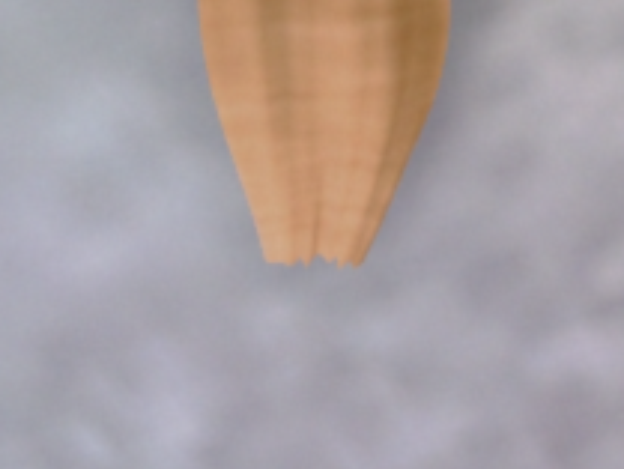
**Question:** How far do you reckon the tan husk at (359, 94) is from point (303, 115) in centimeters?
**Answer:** The tan husk at (359, 94) and point (303, 115) are 0.8cm apart.

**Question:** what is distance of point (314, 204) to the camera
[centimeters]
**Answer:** Looking through the camera, point (314, 204) is about 19.2cm away.

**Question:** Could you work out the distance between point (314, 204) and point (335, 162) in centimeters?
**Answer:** The direct distance between point (314, 204) and point (335, 162) works out to 0.8cm.

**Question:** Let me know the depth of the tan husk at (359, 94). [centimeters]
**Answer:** The estimated depth of the tan husk at (359, 94) from the camera is 17.7cm.

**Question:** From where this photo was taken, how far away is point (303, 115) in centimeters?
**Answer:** The distance from the camera to point (303, 115) comes out to 18.1cm.

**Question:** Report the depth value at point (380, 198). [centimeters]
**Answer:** The depth at point (380, 198) is 19.1cm.

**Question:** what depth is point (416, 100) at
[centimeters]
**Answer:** The distance from the camera to point (416, 100) comes out to 18.0cm.

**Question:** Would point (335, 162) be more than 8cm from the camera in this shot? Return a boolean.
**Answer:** True

